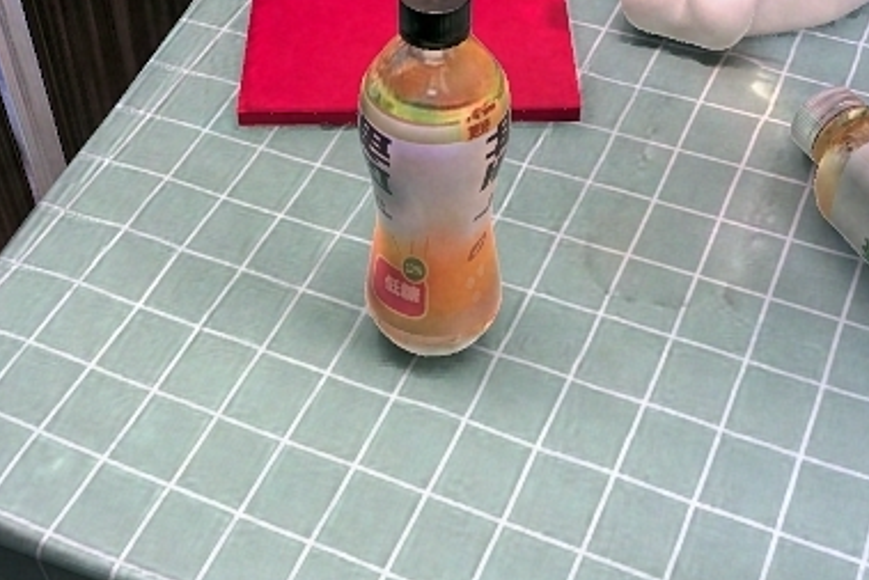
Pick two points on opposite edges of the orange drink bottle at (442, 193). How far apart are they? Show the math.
Physical size ≈ 5.5 cm
Edge pixels: (373, 193), (495, 193)
Size in pixels = 495 - 373 = 122 px
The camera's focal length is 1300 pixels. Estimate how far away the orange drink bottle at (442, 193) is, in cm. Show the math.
Distance from the camera = focal length × physical size / size in pixels = 1300 × 5.5 / 122 = 58.6 cm
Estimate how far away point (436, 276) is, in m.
0.618
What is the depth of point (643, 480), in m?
0.618
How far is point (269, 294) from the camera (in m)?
0.708
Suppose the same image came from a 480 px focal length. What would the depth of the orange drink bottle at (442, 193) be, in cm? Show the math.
Distance from the camera = focal length × physical size / size in pixels = 480 × 5.5 / 122 = 21.6 cm
